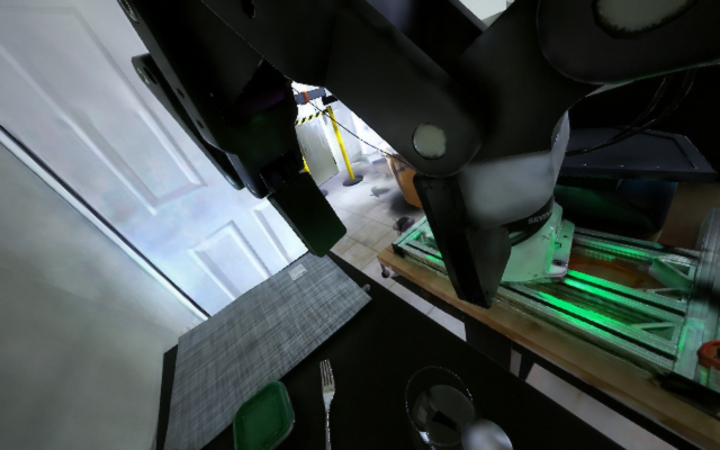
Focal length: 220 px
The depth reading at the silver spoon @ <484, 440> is 181 millimeters.
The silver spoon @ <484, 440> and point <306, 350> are 346 millimeters apart.
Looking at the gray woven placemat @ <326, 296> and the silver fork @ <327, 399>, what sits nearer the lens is the silver fork.
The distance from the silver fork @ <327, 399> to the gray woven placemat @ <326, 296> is 214 millimeters.
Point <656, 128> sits 495 millimeters from the camera.
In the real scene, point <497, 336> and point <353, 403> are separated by 302 millimeters, point to point.
